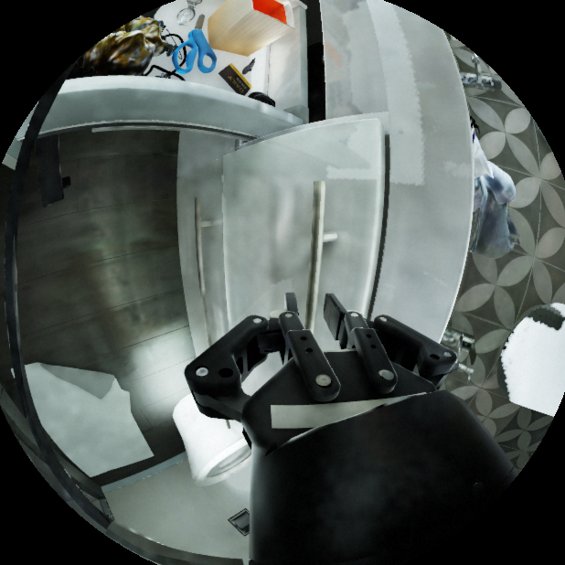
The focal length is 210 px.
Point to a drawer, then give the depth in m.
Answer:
(206, 264), 0.384 m

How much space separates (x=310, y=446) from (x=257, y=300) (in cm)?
25.9

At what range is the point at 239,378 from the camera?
0.242 feet

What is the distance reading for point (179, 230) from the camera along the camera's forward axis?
458mm

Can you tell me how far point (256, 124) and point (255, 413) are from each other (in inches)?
10.91

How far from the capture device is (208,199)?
32.9 centimetres

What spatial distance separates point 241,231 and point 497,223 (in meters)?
0.426

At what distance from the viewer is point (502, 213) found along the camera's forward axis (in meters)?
0.195

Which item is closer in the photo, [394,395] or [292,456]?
[292,456]

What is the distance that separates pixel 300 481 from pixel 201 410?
0.068 m

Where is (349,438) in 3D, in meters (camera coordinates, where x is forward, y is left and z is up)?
(0.031, -0.013, -0.029)

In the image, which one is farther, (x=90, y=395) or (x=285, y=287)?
(x=90, y=395)

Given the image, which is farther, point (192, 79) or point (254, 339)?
point (192, 79)

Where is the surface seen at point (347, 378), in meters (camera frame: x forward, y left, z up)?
(0.076, -0.027, -0.039)

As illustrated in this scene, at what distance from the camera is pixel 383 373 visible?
0.226 feet

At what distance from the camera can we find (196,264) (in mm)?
421

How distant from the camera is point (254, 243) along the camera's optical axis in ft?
0.870

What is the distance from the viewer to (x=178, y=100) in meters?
0.120
